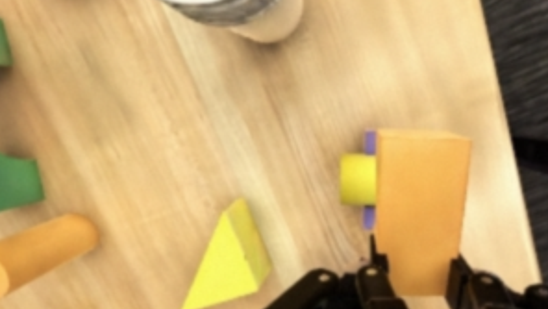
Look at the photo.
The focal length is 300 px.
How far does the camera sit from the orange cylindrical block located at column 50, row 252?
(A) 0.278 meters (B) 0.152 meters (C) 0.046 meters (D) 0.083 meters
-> (A) 0.278 meters
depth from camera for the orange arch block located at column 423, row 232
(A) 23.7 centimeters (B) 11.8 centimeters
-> (B) 11.8 centimeters
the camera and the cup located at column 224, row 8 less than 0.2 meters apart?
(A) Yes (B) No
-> (A) Yes
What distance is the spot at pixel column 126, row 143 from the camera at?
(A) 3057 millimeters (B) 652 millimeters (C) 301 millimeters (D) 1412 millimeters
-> (C) 301 millimeters
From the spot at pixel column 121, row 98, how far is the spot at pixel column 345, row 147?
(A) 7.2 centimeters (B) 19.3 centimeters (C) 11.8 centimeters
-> (B) 19.3 centimeters
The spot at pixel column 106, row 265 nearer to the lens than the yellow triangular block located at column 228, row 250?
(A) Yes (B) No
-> (B) No
